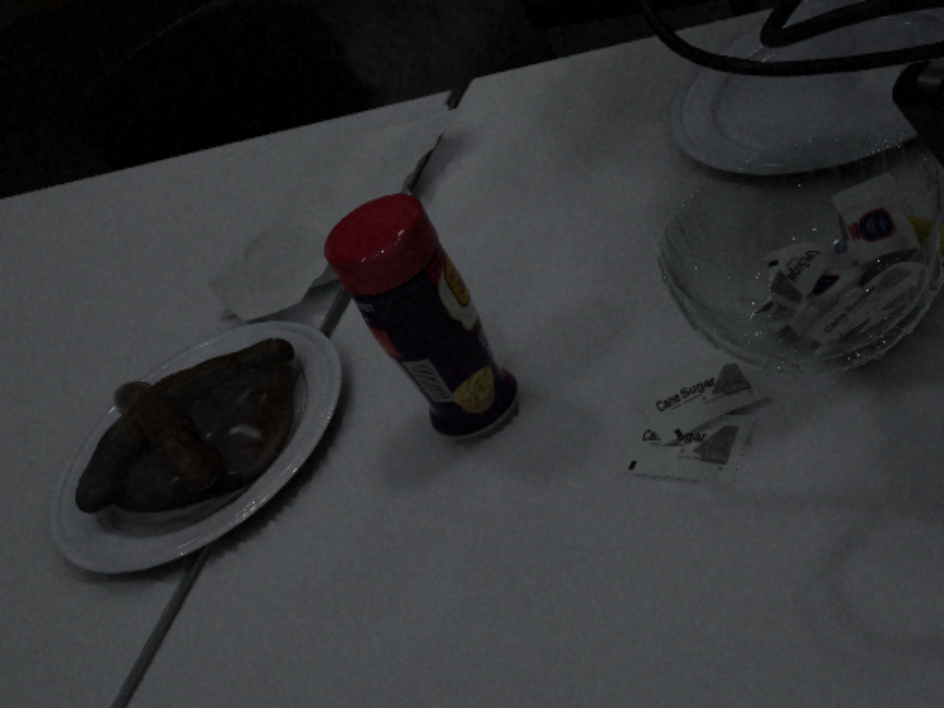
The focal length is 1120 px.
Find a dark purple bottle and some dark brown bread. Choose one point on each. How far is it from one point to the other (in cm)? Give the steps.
Dark purple bottle: pixel (454, 342), depth ≈ 52.0 cm
Dark brown bread: pixel (133, 463), depth ≈ 61.7 cm
Gap across the image ≈ 19.0 cm
Depth gap = 61.7 - 52.0 = 9.7 cm
Distance = sqrt(gap across the image^2 + depth gap^2) = sqrt(19.0^2 + 9.7^2) = 21.3 cm
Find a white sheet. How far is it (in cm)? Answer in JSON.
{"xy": [338, 187], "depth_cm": 81.4}
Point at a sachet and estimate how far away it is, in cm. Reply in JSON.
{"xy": [679, 406], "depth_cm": 50.7}
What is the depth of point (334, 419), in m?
0.618
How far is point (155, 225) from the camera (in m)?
0.914
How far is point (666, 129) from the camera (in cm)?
69.5
